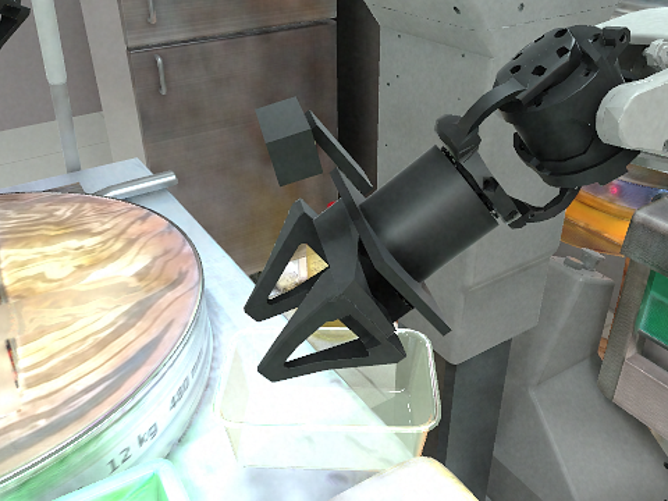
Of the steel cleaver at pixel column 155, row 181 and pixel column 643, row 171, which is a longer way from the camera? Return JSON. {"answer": "pixel column 643, row 171"}
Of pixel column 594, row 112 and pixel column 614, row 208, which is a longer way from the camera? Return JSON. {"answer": "pixel column 614, row 208"}
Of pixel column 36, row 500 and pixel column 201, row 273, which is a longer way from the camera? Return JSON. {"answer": "pixel column 201, row 273"}
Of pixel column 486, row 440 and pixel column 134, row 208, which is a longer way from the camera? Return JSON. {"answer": "pixel column 486, row 440"}
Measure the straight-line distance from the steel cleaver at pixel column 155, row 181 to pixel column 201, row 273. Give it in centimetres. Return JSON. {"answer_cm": 36.8}
